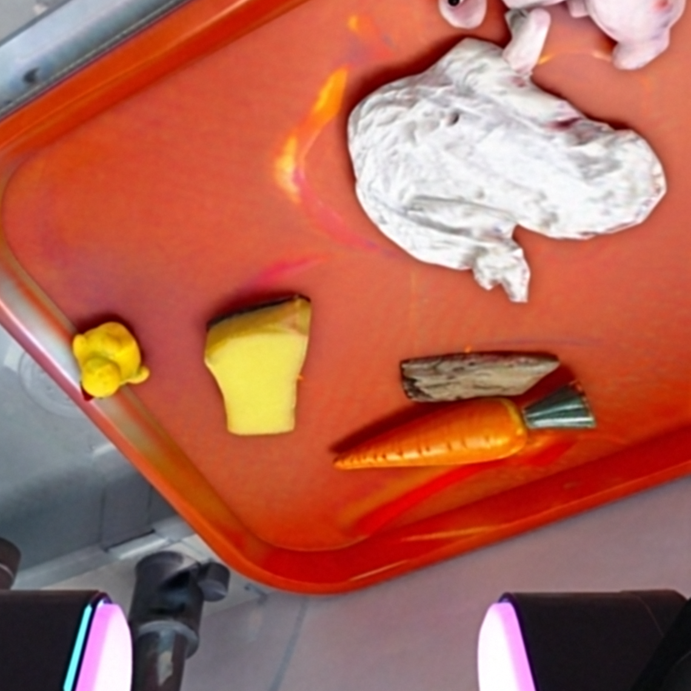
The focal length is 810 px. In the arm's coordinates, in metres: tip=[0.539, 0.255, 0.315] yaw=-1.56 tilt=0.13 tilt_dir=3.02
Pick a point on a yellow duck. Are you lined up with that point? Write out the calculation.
Yellow duck: pixel (102, 375)
Where the gripper would land: (313, 121)
Gap right in the picture ≈ -0.088 m
Gap up in the picture ≈ -0.100 m
Picture right, in the arm's axes = (cos(yaw), sin(yaw)) = (cos(-1.56), sin(-1.56)) = (0.011, -1.000)
Picture up, in the arm's axes = (-sin(yaw), cos(yaw)) = (1.000, 0.011)
Move = gap right × picture right + gap up × picture up = -0.088 × (0.011, -1.000) + (-0.100) × (1.000, 0.011) = (-0.101, 0.087) m
Goal = tip + move = (0.539, 0.255) + (-0.101, 0.087) = (0.438, 0.342) m
Distance to move = √((-0.101)² + 0.087²) = 0.133 m
Lined up (within 0.02 m)? 0.133 ≥ 0.02, so no
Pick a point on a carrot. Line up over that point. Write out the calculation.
Carrot: pixel (484, 432)
Where the gripper would land: (313, 121)
Gap right in the picture ≈ 0.078 m
Gap up in the picture ≈ -0.134 m
Picture right, in the arm's axes = (cos(yaw), sin(yaw)) = (cos(-1.56), sin(-1.56)) = (0.011, -1.000)
Picture up, in the arm's axes = (-sin(yaw), cos(yaw)) = (1.000, 0.011)
Move = gap right × picture right + gap up × picture up = 0.078 × (0.011, -1.000) + (-0.134) × (1.000, 0.011) = (-0.133, -0.079) m
Goal = tip + move = (0.539, 0.255) + (-0.133, -0.079) = (0.406, 0.176) m
Distance to move = √((-0.133)² + (-0.079)²) = 0.155 m
Lined up before the move (within 0.02 m)? 0.155 ≥ 0.02, so no
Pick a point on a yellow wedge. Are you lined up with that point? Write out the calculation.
Yellow wedge: pixel (276, 348)
Where the gripper would land: (313, 121)
Gap right in the picture ≈ -0.015 m
Gap up in the picture ≈ -0.090 m
Picture right, in the arm's axes = (cos(yaw), sin(yaw)) = (cos(-1.56), sin(-1.56)) = (0.011, -1.000)
Picture up, in the arm's axes = (-sin(yaw), cos(yaw)) = (1.000, 0.011)
Move = gap right × picture right + gap up × picture up = -0.015 × (0.011, -1.000) + (-0.090) × (1.000, 0.011) = (-0.090, 0.014) m
Goal = tip + move = (0.539, 0.255) + (-0.090, 0.014) = (0.449, 0.269) m
Distance to move = √((-0.090)² + 0.014²) = 0.091 m
Lined up (within 0.02 m)? 0.091 ≥ 0.02, so no
